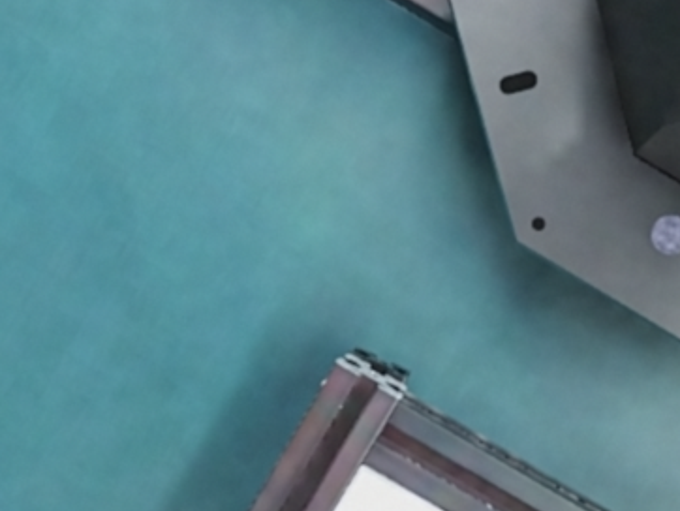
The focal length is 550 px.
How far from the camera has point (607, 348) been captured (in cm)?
17.3

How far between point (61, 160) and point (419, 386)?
0.147m

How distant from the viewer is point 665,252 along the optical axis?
5.39 inches

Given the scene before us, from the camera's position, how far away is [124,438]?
0.678 feet

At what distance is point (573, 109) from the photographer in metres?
0.149

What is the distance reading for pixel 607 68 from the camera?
0.485 ft

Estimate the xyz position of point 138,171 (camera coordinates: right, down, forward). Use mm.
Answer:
(-64, -26, 217)

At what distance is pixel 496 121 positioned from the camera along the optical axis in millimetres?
153

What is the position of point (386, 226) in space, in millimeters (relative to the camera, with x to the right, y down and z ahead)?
(19, -9, 196)

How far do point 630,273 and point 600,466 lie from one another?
0.248 feet

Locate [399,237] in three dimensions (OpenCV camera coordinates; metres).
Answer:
(0.024, -0.005, 0.194)

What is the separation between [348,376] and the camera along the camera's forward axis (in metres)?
0.146

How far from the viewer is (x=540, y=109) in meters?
0.151

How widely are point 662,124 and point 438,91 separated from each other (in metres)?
0.086

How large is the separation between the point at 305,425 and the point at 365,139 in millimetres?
102

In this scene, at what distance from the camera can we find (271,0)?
0.211m
